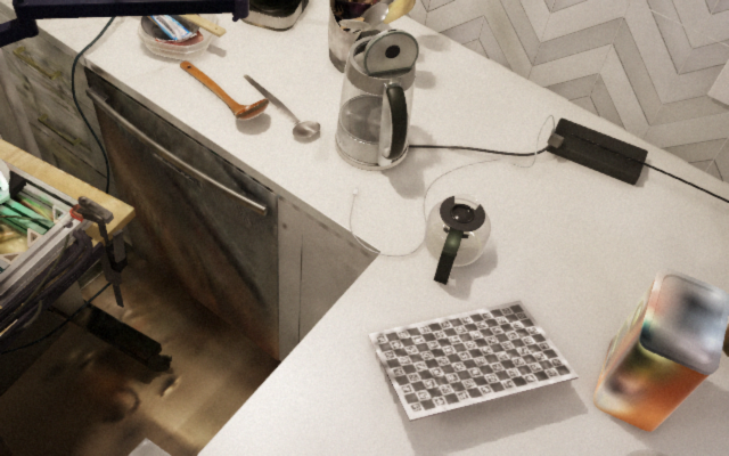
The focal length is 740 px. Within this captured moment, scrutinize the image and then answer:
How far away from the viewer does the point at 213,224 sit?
181.4 cm

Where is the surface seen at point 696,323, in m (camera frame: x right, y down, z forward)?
(0.499, 0.143, 1.109)

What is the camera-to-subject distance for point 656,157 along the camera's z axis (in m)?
1.628

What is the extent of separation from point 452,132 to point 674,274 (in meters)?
0.617

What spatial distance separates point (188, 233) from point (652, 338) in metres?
1.244

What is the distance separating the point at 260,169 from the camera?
1507mm

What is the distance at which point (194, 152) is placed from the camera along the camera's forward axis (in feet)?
5.389

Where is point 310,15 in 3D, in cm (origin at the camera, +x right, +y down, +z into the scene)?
(-13.4, -52.8, 183.1)

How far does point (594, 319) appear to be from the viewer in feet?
4.442

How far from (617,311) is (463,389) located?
14.94 inches

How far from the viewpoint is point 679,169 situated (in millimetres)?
1612

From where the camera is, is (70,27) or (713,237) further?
(70,27)

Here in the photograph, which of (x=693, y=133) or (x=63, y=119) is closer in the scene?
(x=693, y=133)

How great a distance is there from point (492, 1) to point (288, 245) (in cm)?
72.1

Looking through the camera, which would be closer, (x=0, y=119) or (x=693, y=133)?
(x=693, y=133)

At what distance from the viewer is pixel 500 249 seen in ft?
4.709

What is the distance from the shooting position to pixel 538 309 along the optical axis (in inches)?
53.42
